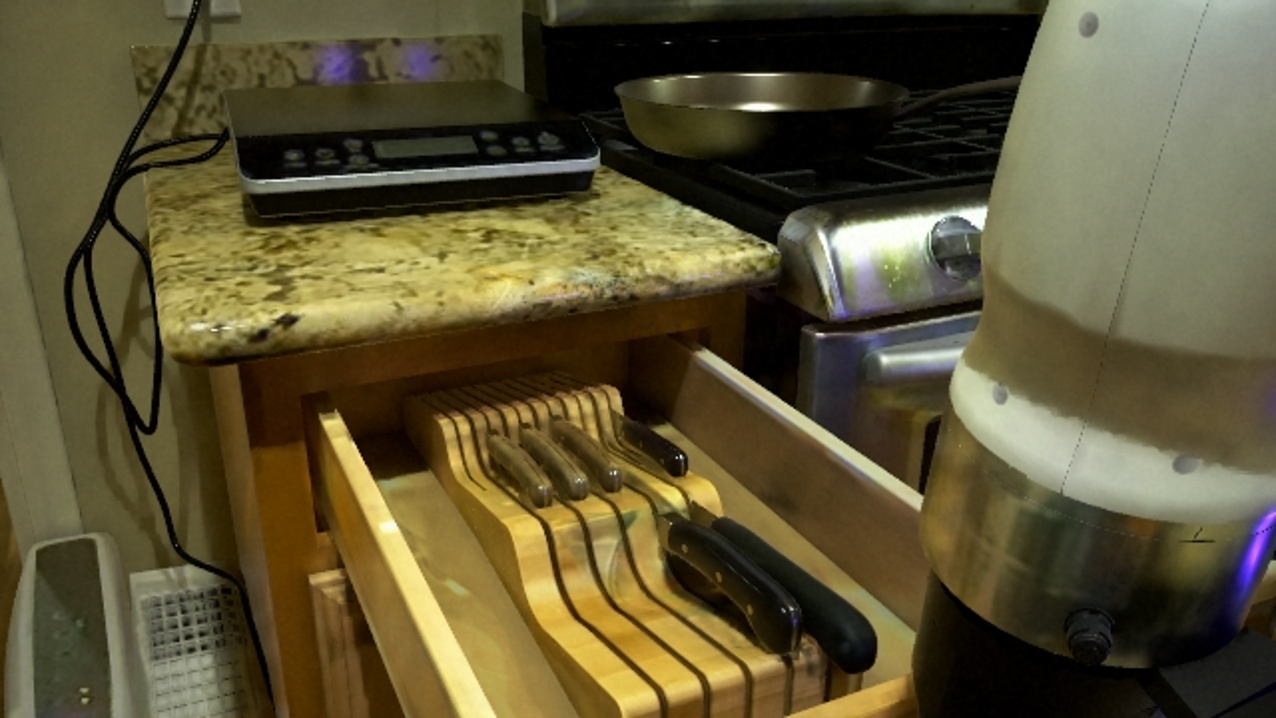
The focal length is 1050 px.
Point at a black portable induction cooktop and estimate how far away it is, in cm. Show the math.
Location: (389, 128)
Edges: (233, 155), (595, 142)
Size in the image = sqrt((595 - 233)^2 + (155 - 142)^2) = 362 px
True size: about 29.1 cm
Distance = focal length * true size / size in the image = 1050 * 29.1 / 362 = 84.4 cm
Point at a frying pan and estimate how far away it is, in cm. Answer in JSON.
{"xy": [840, 114], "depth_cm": 88.0}
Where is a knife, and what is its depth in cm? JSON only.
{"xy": [567, 433], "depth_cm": 70.6}
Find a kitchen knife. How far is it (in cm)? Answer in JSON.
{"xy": [674, 533], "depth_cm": 59.2}
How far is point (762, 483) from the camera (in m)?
0.74
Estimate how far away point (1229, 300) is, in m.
0.21
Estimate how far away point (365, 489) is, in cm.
60.1
